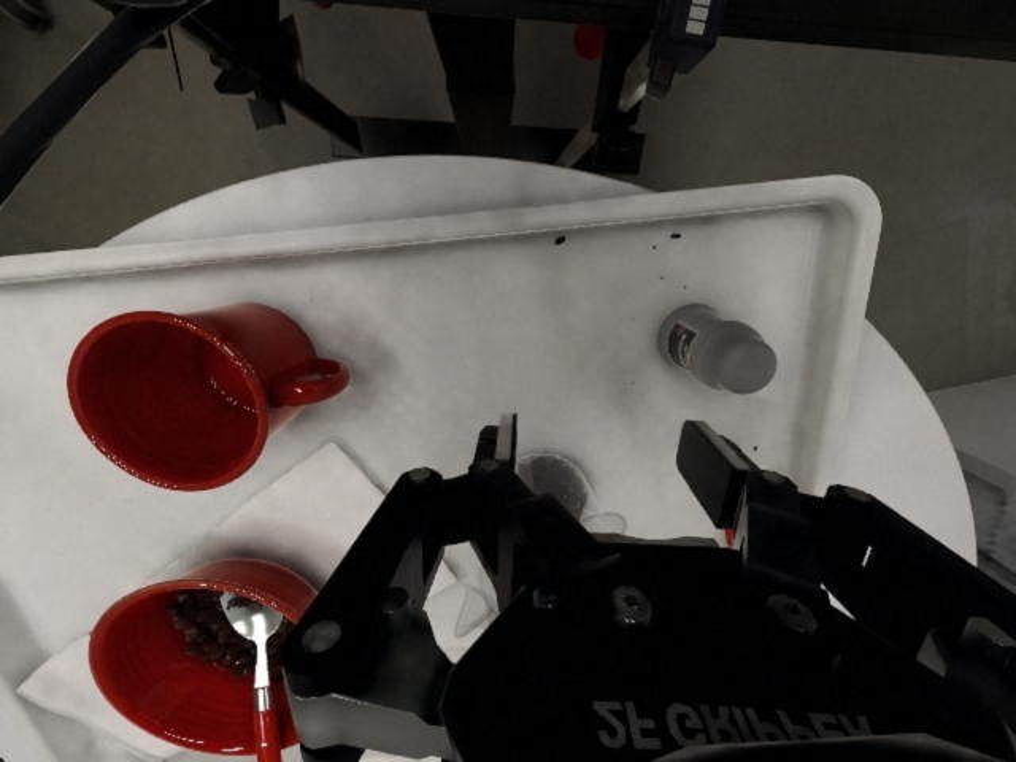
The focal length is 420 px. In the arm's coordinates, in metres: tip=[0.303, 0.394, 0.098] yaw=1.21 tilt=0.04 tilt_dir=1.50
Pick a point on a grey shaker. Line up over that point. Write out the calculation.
Grey shaker: pixel (696, 346)
Spot straight below the gripper: (559, 357)
Error right in the picture ~ 0.066 m
Error up in the picture ~ 0.022 m
Picture right, in the arm's axes = (cos(yaw), sin(yaw)) = (cos(1.21), sin(1.21)) = (0.353, 0.936)
Picture up, in the arm's axes = (-sin(yaw), cos(yaw)) = (-0.936, 0.353)
Move = error right * picture right + error up * picture up = 0.066 * (0.353, 0.936) + 0.022 * (-0.936, 0.353) = (0.003, 0.070) m
Goal = tip + move = (0.303, 0.394) + (0.003, 0.070) = (0.306, 0.464) m
Length of the move = sqrt(0.003**2 + 0.070**2) = 0.070 m
Lined up to begin with (within 0.02 m)? 0.070 >= 0.02, so no
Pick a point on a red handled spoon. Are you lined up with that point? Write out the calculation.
Red handled spoon: pixel (264, 721)
Spot straight below the gripper: (559, 357)
Error right in the picture ~ -0.203 m
Error up in the picture ~ -0.260 m
Picture right, in the arm's axes = (cos(yaw), sin(yaw)) = (cos(1.21), sin(1.21)) = (0.353, 0.936)
Picture up, in the arm's axes = (-sin(yaw), cos(yaw)) = (-0.936, 0.353)
Move = error right * picture right + error up * picture up = -0.203 * (0.353, 0.936) + (-0.260) * (-0.936, 0.353) = (0.172, -0.282) m
Goal = tip + move = (0.303, 0.394) + (0.172, -0.282) = (0.475, 0.112) m
Length of the move = sqrt(0.172**2 + (-0.282)**2) = 0.330 m
Lined up (within 0.02 m)? 0.330 >= 0.02, so no
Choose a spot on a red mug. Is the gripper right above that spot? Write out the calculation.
Red mug: pixel (234, 389)
Spot straight below the gripper: (559, 357)
Error right in the picture ~ -0.217 m
Error up in the picture ~ -0.026 m
Picture right, in the arm's axes = (cos(yaw), sin(yaw)) = (cos(1.21), sin(1.21)) = (0.353, 0.936)
Picture up, in the arm's axes = (-sin(yaw), cos(yaw)) = (-0.936, 0.353)
Move = error right * picture right + error up * picture up = -0.217 * (0.353, 0.936) + (-0.026) * (-0.936, 0.353) = (-0.052, -0.212) m
Goal = tip + move = (0.303, 0.394) + (-0.052, -0.212) = (0.251, 0.182) m
Length of the move = sqrt((-0.052)**2 + (-0.212)**2) = 0.218 m
Lined up (within 0.02 m)? 0.218 >= 0.02, so no
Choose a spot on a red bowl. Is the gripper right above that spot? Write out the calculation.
Red bowl: pixel (134, 662)
Spot straight below the gripper: (559, 357)
Error right in the picture ~ -0.297 m
Error up in the picture ~ -0.221 m
Picture right, in the arm's axes = (cos(yaw), sin(yaw)) = (cos(1.21), sin(1.21)) = (0.353, 0.936)
Picture up, in the arm's axes = (-sin(yaw), cos(yaw)) = (-0.936, 0.353)
Move = error right * picture right + error up * picture up = -0.297 * (0.353, 0.936) + (-0.221) * (-0.936, 0.353) = (0.102, -0.356) m
Goal = tip + move = (0.303, 0.394) + (0.102, -0.356) = (0.405, 0.038) m
Length of the move = sqrt(0.102**2 + (-0.356)**2) = 0.370 m
Lined up (within 0.02 m)? 0.370 >= 0.02, so no
